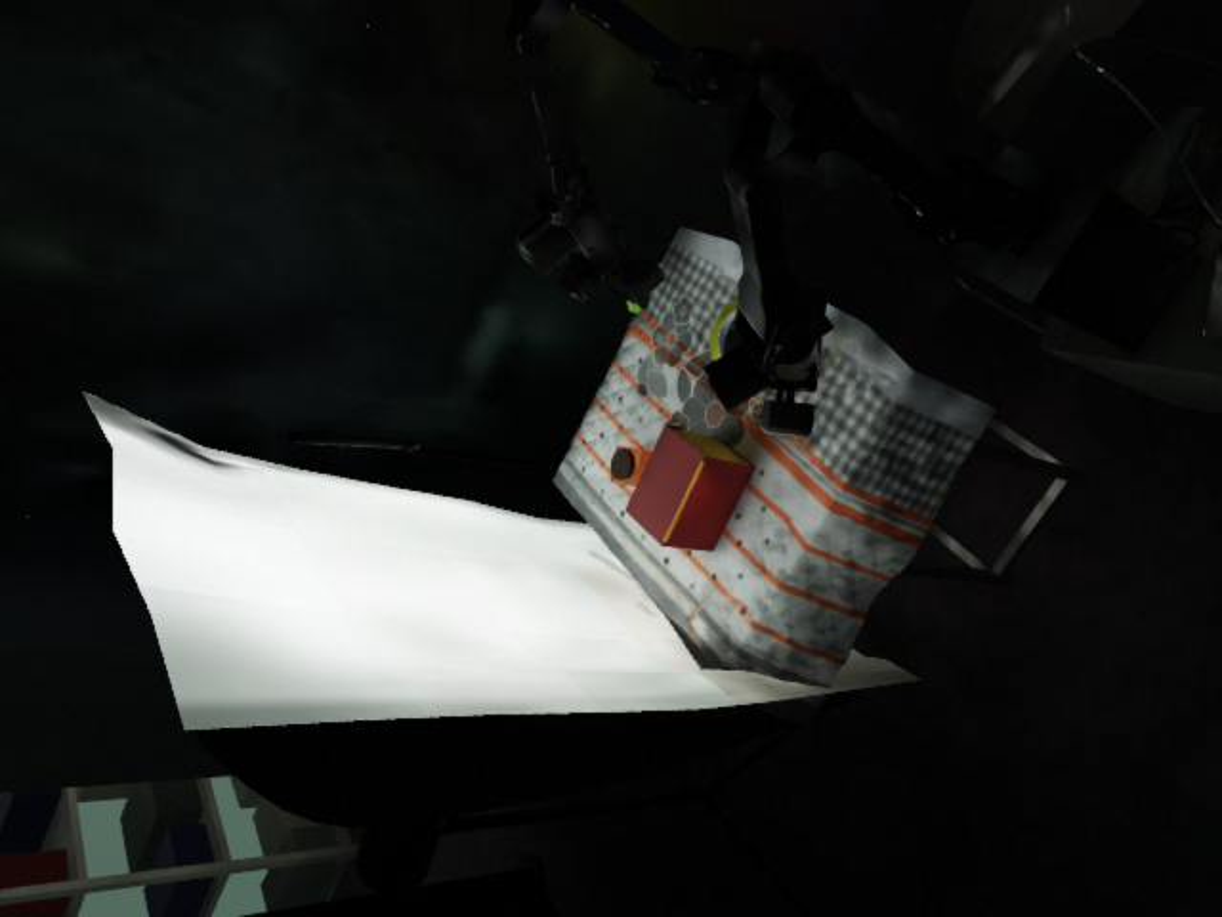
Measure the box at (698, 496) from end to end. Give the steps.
Real size ≈ 13.9 cm
Opposite edges: (643, 468), (732, 513)
Size in the image = √((732 - 643)² + (513 - 468)²) = 100 px
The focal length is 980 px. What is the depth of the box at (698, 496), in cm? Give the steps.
Distance = focal length · real size / size in the image = 980 · 13.9 / 100 = 136.2 cm
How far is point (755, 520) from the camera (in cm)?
134.4
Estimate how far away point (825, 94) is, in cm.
83.0
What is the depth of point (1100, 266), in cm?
111.2
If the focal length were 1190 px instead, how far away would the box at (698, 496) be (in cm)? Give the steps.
Distance = focal length · real size / size in the image = 1190 · 13.9 / 100 = 165.4 cm
